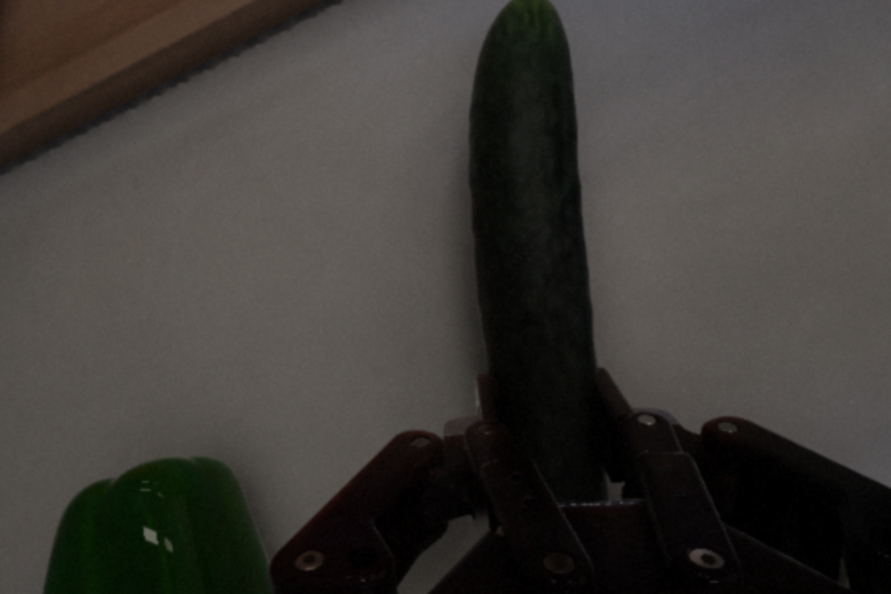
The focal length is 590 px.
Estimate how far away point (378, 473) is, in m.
0.142
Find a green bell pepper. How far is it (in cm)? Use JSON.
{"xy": [149, 552], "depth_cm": 19.6}
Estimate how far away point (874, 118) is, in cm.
22.5
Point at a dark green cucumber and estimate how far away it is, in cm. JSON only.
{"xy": [546, 426], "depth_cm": 18.3}
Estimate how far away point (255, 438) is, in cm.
26.2
